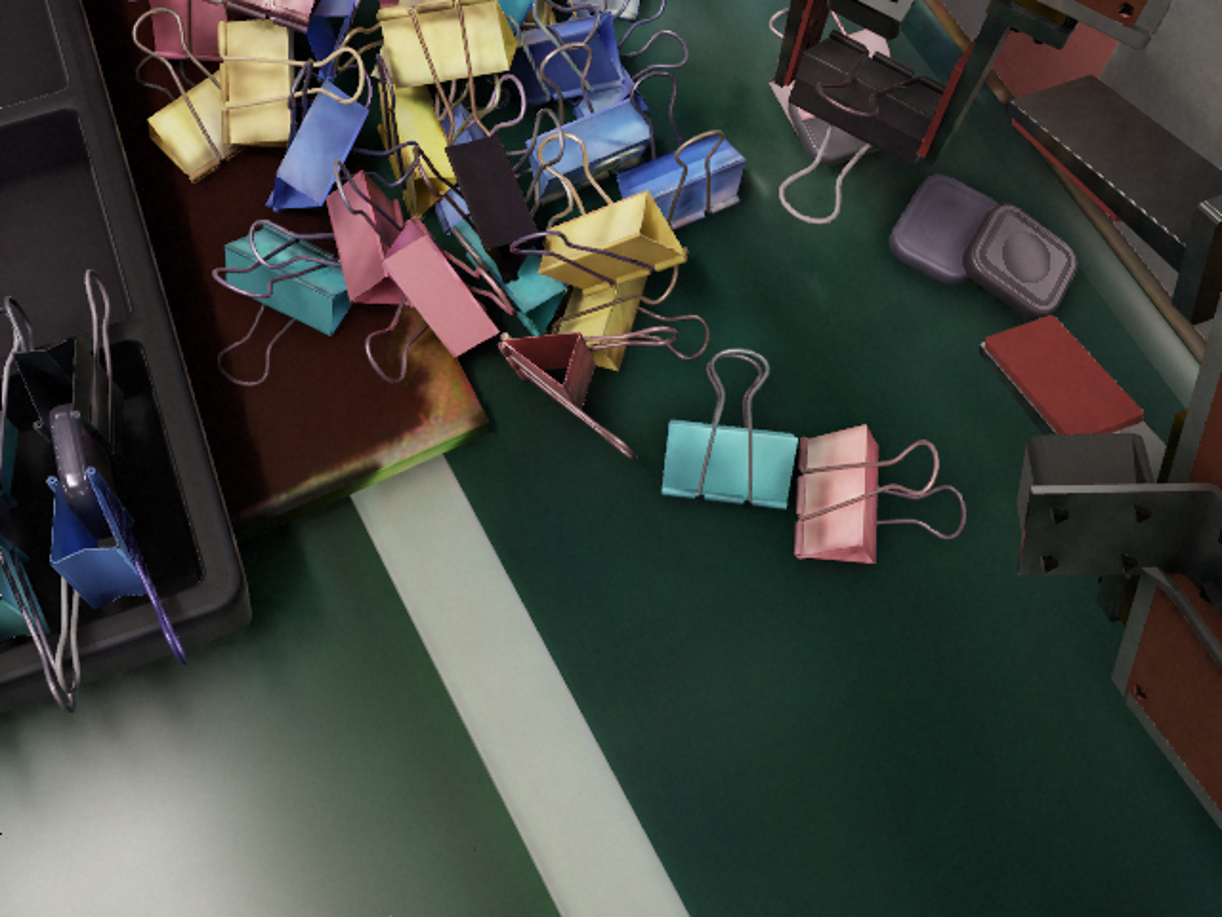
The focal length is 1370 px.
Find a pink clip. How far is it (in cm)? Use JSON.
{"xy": [365, 237], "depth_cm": 56.6}
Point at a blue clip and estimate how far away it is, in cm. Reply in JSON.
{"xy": [331, 130], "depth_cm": 58.8}
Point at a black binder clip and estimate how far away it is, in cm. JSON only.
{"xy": [856, 106], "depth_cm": 48.6}
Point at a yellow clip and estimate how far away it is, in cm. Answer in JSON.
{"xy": [168, 128], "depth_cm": 59.3}
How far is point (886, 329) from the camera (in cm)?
60.4
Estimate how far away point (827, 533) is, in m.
0.552
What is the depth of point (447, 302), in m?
0.563
